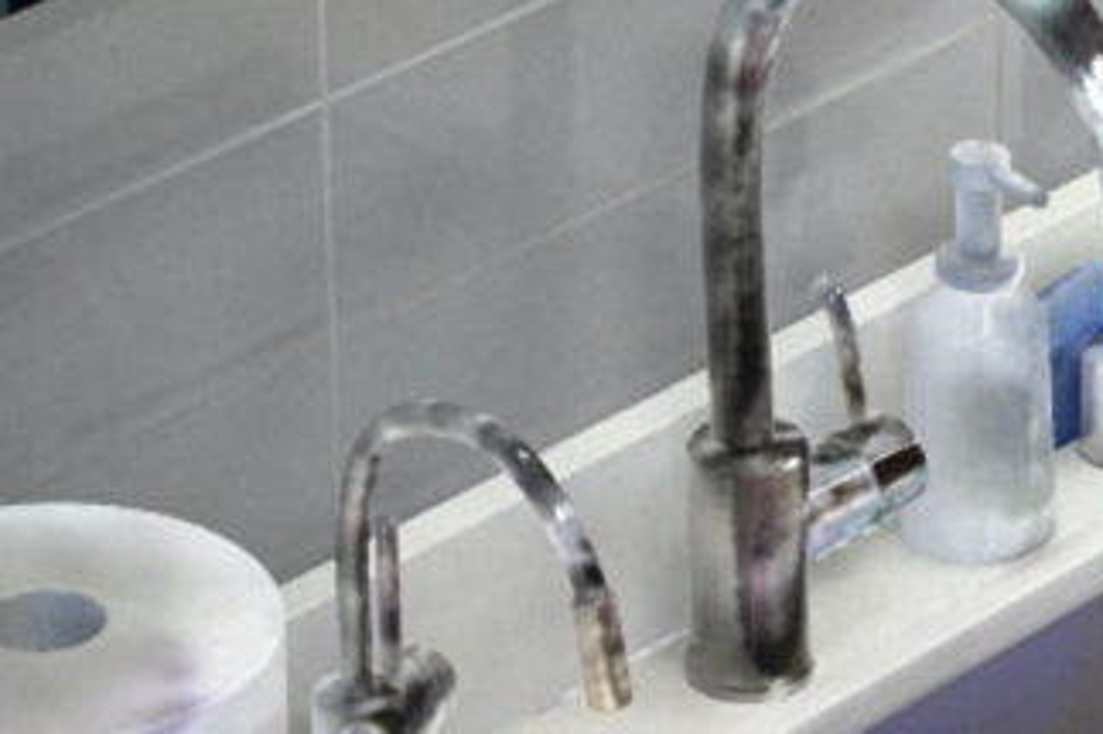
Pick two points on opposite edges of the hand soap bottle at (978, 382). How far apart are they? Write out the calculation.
Real size ≈ 19.0 cm
Edge pixels: (978, 139), (978, 566)
Size in pixels = 566 - 139 = 427 px
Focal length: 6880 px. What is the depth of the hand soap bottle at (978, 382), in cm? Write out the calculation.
Distance = focal length × real size / size in pixels = 6880 × 19.0 / 427 = 306.1 cm
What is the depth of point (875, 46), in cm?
291.6
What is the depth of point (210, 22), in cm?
259.1
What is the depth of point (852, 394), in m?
2.891
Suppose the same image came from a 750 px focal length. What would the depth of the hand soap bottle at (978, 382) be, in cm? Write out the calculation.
Distance = focal length × real size / size in pixels = 750 × 19.0 / 427 = 33.4 cm
